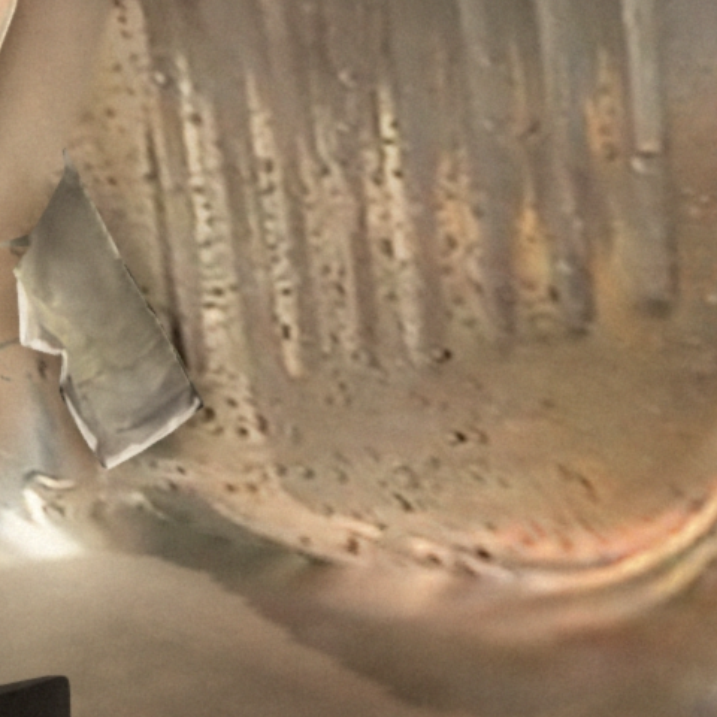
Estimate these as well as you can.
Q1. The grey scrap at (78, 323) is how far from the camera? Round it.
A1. approximately 30cm

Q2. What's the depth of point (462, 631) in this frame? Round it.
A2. approximately 25cm

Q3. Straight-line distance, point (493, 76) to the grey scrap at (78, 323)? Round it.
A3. approximately 15cm

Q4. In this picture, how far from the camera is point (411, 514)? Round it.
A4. approximately 28cm

